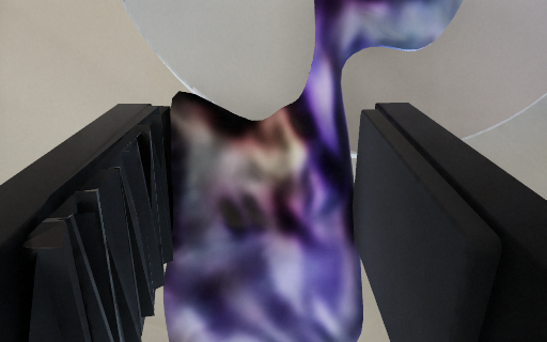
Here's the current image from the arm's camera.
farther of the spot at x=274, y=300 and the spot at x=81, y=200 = the spot at x=274, y=300
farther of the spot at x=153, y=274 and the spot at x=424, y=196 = the spot at x=153, y=274
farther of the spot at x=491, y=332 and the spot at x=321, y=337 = the spot at x=321, y=337
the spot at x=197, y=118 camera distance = 7.5 centimetres
